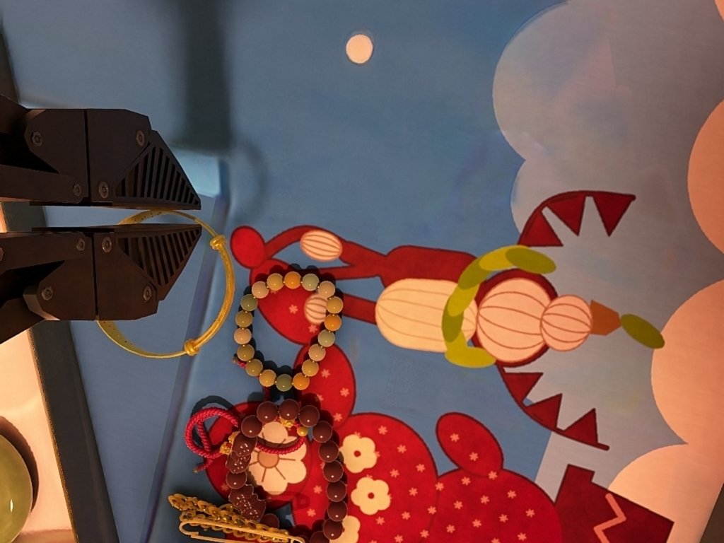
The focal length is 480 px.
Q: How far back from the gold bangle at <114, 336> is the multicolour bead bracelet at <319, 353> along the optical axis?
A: 6 centimeters
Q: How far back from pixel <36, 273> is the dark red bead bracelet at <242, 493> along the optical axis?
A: 15 centimeters
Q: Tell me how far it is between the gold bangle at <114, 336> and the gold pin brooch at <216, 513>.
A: 14 centimeters
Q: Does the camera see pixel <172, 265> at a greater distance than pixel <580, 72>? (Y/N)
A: N
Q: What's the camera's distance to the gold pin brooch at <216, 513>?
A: 27 centimeters
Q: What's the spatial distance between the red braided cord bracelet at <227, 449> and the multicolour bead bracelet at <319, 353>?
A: 8 centimeters
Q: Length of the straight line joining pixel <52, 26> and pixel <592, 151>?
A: 29 centimeters
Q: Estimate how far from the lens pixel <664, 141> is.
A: 24 centimeters
